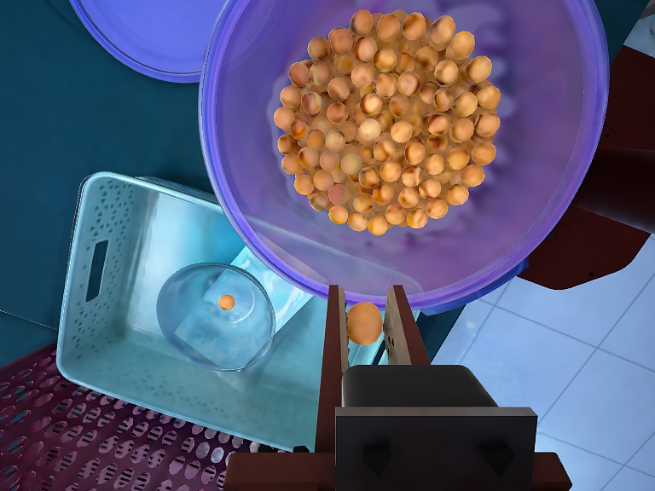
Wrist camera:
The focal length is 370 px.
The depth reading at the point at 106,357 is 40.5cm.
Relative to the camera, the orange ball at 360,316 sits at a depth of 14.1cm.
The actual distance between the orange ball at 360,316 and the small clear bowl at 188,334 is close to 31.4cm.
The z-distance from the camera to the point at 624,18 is 31.9cm.
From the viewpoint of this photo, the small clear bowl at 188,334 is 39.9cm away.
